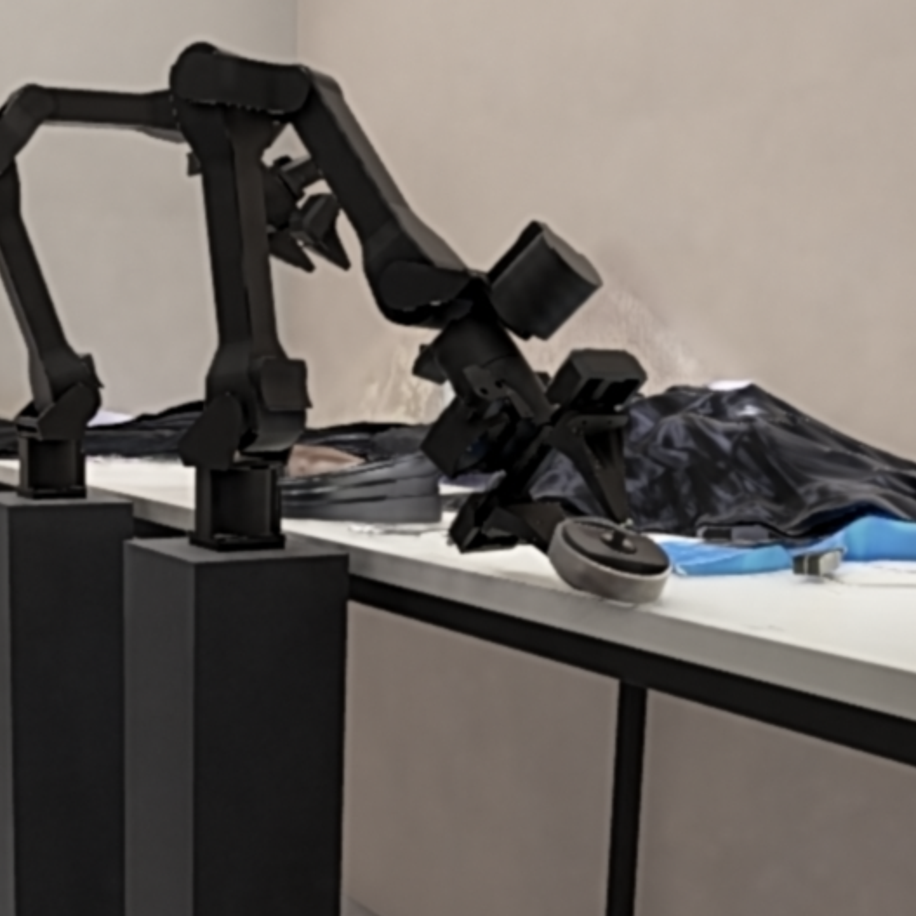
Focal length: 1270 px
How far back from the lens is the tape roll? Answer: 83.0 centimeters
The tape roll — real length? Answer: 8.1 centimeters
